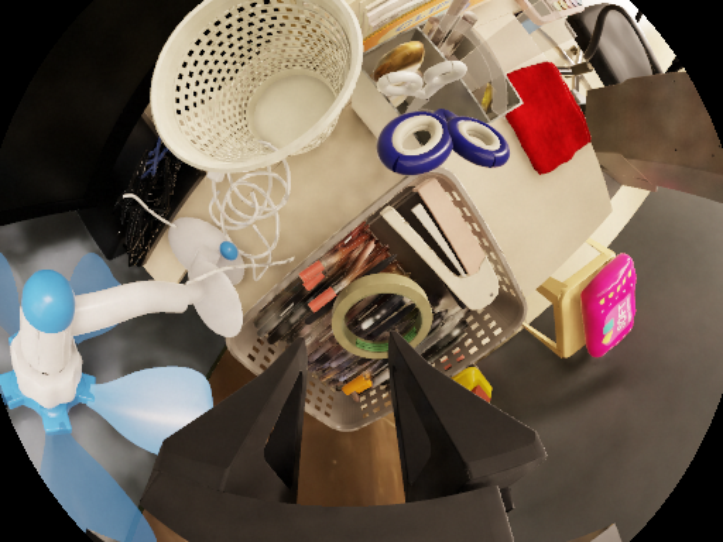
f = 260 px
- Range to pixel [429, 229]? Say it as you would aloud.
- two hundred thirty-six millimetres
- What distance separates the red cloth at [542, 96] from the camera? Say it as you would aloud.
- two hundred twenty-three millimetres
- For the log: distance between the blue scissors at [435, 150] and the stapler at [415, 215]? Say it as you would aloud.
- one hundred twenty-four millimetres
- I'd like the distance from the camera to the round white basket at [284, 113]. Say it as you would aloud.
- two hundred forty-four millimetres
- Given the blue scissors at [435, 150] and pixel [595, 407], return the one farther from the camera.
- pixel [595, 407]
